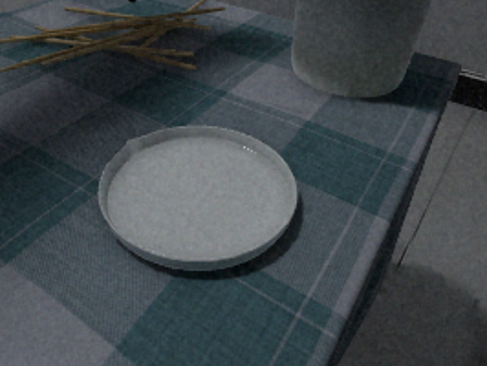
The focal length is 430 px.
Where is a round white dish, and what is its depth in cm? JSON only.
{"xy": [251, 189], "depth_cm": 27.4}
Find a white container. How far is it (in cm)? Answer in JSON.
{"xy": [368, 8], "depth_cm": 32.7}
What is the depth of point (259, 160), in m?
0.298
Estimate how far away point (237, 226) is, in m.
0.249
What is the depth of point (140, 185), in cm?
27.4
